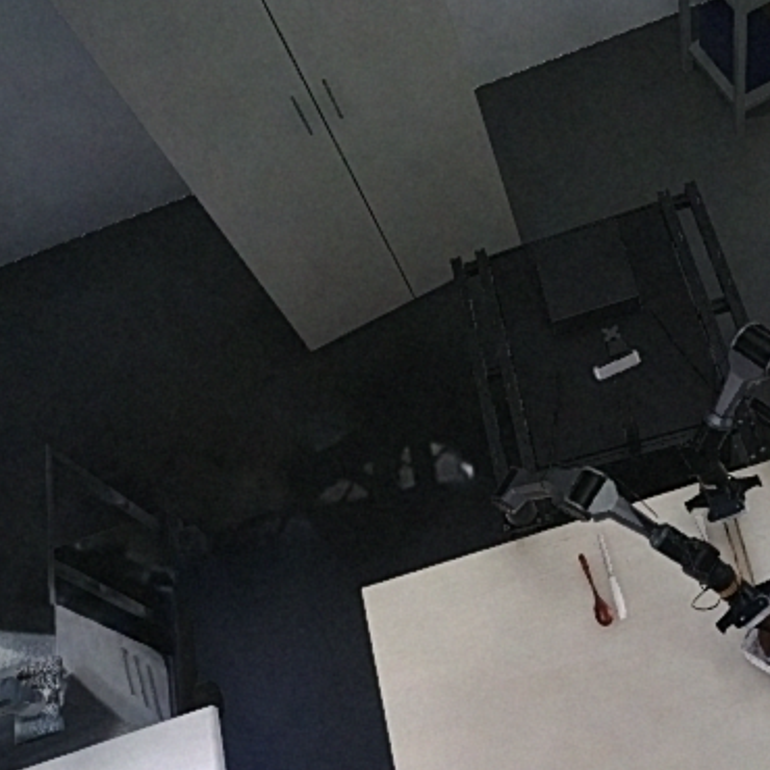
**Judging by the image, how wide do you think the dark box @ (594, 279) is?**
0.23 meters

